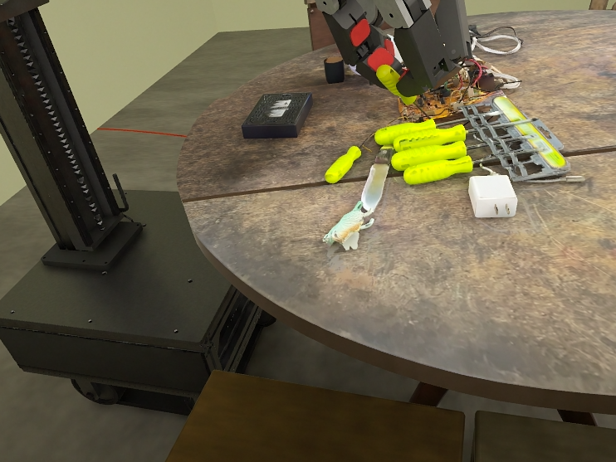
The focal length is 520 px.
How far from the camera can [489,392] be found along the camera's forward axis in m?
0.460

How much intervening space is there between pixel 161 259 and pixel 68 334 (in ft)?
0.824

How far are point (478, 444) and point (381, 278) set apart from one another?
0.338 meters

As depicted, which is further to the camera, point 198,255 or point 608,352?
point 198,255

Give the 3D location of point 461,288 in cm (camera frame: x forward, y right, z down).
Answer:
(53.9, 15.9, 5.9)

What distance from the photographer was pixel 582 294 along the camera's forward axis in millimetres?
514

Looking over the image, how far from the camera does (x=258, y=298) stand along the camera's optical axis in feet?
1.907

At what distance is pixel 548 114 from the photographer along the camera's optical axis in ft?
2.671

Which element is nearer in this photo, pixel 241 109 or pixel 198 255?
pixel 241 109

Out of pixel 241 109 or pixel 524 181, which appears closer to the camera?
pixel 524 181

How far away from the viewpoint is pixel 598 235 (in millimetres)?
579

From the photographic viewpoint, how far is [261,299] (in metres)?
0.577

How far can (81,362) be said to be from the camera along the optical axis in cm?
112.5

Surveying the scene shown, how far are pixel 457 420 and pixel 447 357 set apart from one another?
13.45 inches

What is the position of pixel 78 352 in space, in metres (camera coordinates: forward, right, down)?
(1.102, -0.488, 0.258)

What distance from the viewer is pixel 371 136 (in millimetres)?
826

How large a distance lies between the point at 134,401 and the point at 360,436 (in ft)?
2.704
